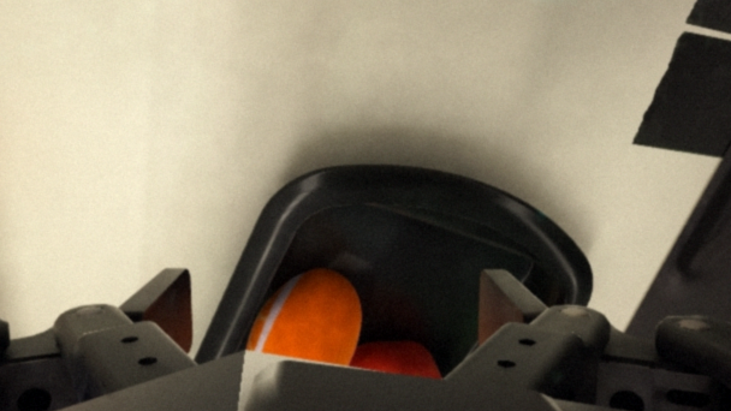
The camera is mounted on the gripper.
What is the distance between the camera and the point at x=308, y=5, in cm? Digits only. 21.1
How much distance separates the camera from the point at x=422, y=344, in cm? Digits only. 30.1
So how much further back is the point at x=664, y=252 than the point at x=386, y=147, then, in cm? Digits only. 5.4
how far apart the point at x=408, y=143 and the point at x=664, y=252
Answer in cm. Digits only. 14.9
I want to know how far the point at x=574, y=321 is from the camera. Answer in cm. Digits only. 10.5
The point at x=386, y=147 to the point at x=340, y=231, how far, in cm? Digits only. 4.3
what is distance between the point at x=422, y=344 and the point at x=308, y=5
Answer in cm. Digits only. 17.6
